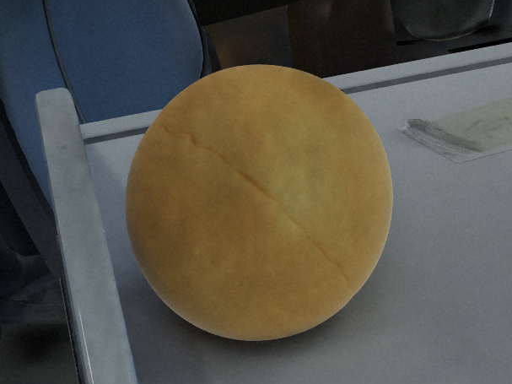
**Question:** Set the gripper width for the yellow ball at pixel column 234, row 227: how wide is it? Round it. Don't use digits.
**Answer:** Seven centimetres.

